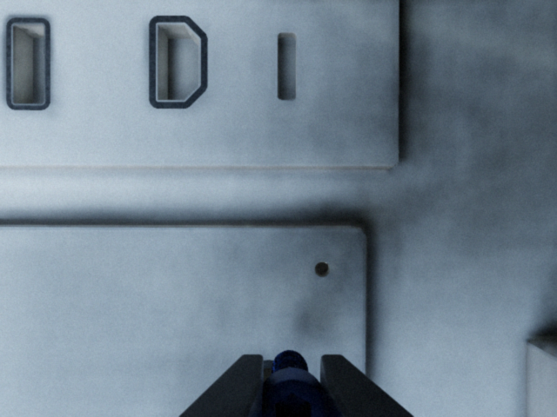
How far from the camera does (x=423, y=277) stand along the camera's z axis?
145mm

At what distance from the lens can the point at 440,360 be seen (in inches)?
5.72

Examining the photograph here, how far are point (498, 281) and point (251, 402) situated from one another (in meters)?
0.087

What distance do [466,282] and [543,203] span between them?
29 mm

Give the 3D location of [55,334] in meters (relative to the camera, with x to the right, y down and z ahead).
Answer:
(-0.055, 0.031, 0.137)

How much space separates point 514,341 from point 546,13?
0.087 metres

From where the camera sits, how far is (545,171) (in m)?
0.145

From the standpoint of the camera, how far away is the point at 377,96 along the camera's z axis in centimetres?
13.6

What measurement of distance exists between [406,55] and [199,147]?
0.059 m

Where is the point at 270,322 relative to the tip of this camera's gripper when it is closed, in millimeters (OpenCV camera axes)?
(-4, -6, 27)

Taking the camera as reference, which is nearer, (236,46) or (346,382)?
(346,382)

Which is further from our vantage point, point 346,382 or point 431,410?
point 431,410

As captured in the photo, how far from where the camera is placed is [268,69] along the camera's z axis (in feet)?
0.446

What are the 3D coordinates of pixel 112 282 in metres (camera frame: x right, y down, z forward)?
(-0.041, 0.018, 0.136)

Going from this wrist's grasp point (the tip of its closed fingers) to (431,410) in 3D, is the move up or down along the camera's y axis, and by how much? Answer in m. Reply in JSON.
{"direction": "down", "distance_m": 0.019}

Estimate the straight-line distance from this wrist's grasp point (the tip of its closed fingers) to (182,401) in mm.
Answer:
40

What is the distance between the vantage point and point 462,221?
0.476ft

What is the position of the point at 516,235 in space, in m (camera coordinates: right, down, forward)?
(0.063, 0.007, 0.145)

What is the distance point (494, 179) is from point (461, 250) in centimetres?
2.1

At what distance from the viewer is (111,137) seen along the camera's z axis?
0.447ft

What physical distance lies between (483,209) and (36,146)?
0.116 meters

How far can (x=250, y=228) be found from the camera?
0.137 meters

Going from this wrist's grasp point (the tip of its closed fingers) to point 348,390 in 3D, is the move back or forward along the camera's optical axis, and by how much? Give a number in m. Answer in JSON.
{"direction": "back", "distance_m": 0.020}

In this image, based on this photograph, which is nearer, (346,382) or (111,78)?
(346,382)

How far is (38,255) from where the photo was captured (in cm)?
13.6
